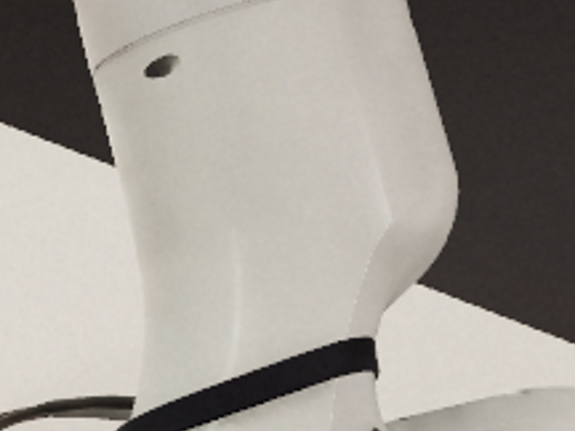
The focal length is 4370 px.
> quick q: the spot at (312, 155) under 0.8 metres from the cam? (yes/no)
no
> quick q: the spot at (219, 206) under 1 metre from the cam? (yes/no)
no
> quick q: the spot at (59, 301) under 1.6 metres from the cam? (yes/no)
no
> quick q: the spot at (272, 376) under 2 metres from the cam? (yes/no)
yes
